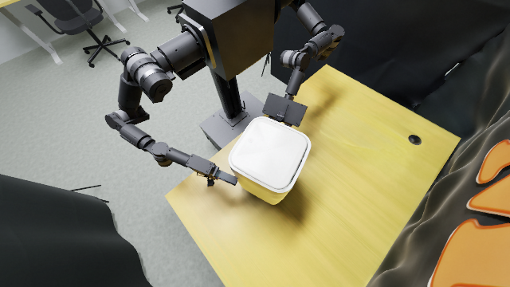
The estimated width of the white garbage bin is 0.216 m.
The camera is separated from the white garbage bin by 0.537 m.
